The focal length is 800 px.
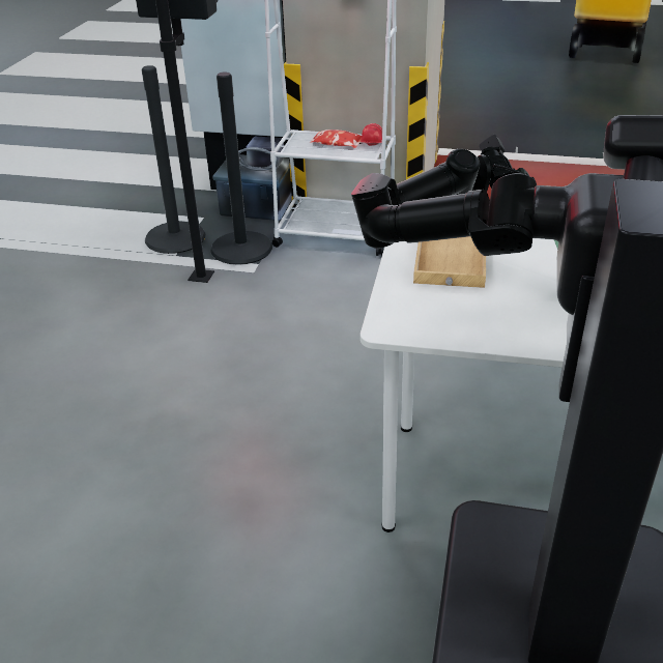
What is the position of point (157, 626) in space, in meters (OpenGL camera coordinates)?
(-0.499, -0.847, -2.305)

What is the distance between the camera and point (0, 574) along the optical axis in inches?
97.09

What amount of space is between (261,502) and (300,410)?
18.55 inches

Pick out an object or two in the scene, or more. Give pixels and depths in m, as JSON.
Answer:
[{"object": "snack bag", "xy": [344, 139], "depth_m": 3.828}, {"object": "post", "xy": [228, 124], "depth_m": 3.623}]

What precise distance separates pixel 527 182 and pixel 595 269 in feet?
0.739

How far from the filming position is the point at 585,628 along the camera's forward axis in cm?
170.9

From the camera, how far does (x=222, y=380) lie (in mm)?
3197

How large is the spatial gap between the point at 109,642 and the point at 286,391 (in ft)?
3.851

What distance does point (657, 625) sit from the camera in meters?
1.904

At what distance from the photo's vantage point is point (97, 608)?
2.358m

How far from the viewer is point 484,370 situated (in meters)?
3.206

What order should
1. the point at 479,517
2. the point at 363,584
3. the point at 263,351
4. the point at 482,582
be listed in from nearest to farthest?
1. the point at 482,582
2. the point at 479,517
3. the point at 363,584
4. the point at 263,351

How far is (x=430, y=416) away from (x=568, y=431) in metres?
1.464

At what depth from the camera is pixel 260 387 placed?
3155 mm

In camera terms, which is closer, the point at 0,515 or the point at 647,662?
the point at 647,662

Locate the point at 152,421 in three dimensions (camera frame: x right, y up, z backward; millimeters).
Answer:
(-672, -337, -3015)

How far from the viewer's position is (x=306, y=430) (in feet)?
9.681

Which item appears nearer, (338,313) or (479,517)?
(479,517)
